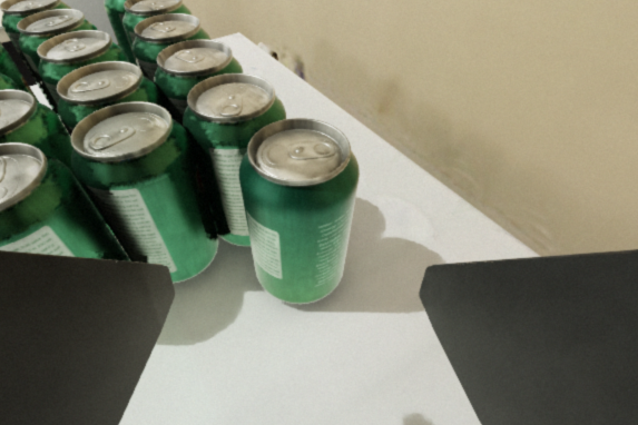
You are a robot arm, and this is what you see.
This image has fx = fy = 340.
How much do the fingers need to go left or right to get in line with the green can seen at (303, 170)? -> 5 mm right
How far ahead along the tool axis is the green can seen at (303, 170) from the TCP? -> 83 mm
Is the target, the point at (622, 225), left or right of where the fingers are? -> right
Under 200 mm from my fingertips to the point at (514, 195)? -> no
